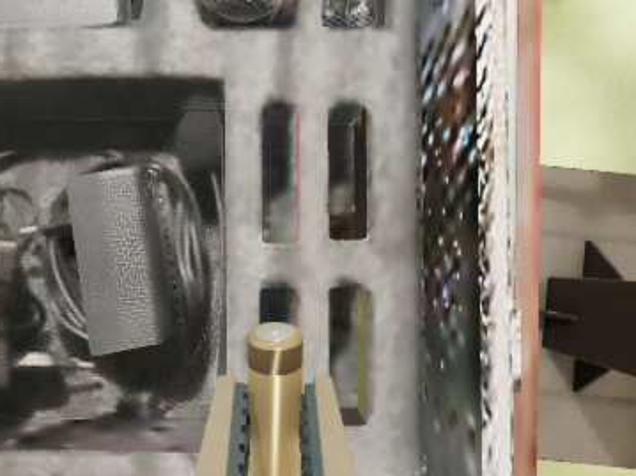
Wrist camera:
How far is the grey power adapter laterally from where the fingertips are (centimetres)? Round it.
left: 6
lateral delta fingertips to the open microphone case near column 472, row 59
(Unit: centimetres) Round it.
right: 6
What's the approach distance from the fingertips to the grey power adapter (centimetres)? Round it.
8
